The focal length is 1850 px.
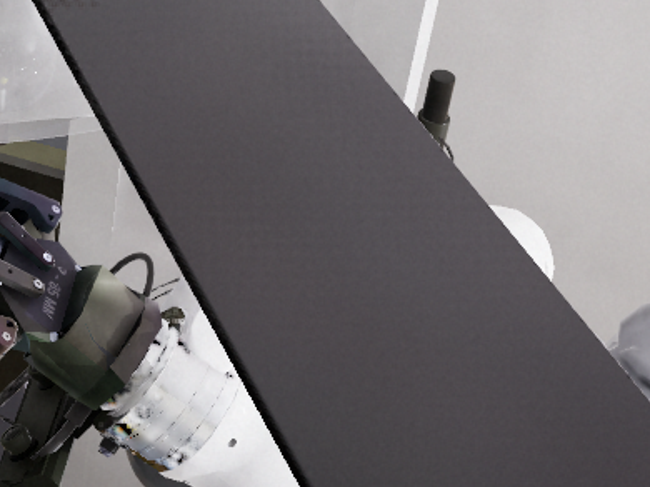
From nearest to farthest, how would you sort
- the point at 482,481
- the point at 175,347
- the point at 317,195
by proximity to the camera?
the point at 482,481 < the point at 317,195 < the point at 175,347

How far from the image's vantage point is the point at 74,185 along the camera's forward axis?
8.161 feet

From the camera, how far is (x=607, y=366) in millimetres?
619

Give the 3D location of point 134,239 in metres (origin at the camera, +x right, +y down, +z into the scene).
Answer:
(-0.256, -0.005, 2.478)

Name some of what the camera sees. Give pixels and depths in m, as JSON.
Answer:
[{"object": "dark grey flat panel", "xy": [500, 431], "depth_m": 0.570}]

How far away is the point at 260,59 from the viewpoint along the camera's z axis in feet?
2.314

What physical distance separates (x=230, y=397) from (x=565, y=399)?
490mm

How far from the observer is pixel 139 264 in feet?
8.174

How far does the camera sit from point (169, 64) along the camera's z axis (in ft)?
2.226

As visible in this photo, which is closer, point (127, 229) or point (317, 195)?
point (317, 195)

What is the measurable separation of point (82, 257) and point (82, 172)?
13.9cm

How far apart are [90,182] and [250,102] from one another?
1814 mm

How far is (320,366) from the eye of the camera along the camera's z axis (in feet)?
1.853

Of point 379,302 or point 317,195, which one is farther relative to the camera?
point 317,195

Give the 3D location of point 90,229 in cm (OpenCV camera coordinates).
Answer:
(-31.8, -1.9, 251.0)

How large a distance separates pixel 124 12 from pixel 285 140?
0.286ft

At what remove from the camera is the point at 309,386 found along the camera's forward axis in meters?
0.555

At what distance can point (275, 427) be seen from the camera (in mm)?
536
